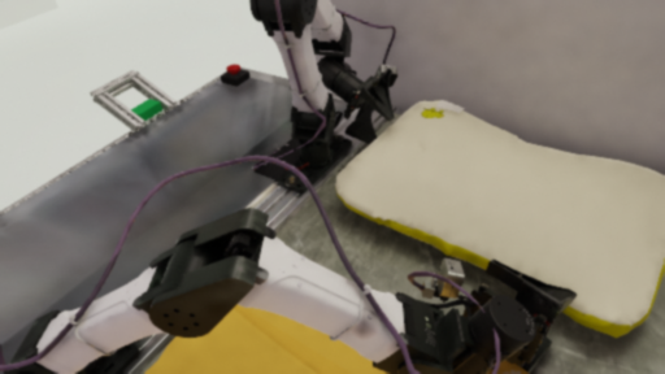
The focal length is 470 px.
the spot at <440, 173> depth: 0.832 metres
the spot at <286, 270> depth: 0.453 metres
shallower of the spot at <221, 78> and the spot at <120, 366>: the spot at <120, 366>
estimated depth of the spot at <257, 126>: 1.176 metres
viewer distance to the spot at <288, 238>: 0.875 metres
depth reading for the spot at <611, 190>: 0.770 metres
